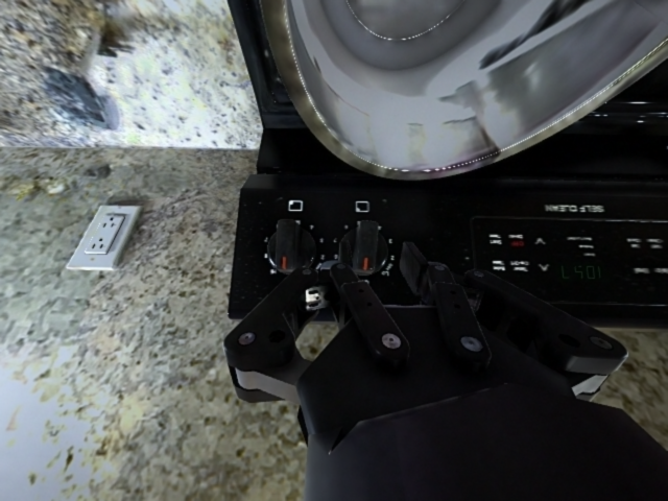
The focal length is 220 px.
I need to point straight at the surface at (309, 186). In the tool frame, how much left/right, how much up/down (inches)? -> 2.3 in left; 1.2 in up
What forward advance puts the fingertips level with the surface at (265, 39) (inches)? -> 6.9 in
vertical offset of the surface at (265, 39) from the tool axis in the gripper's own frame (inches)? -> 7.1 in up
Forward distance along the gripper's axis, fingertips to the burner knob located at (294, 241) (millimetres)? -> 35 mm
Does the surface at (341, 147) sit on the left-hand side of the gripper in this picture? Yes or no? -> Yes
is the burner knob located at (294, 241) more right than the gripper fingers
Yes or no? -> No
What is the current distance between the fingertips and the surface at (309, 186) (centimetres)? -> 13.1 cm
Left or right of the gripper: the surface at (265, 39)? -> Left
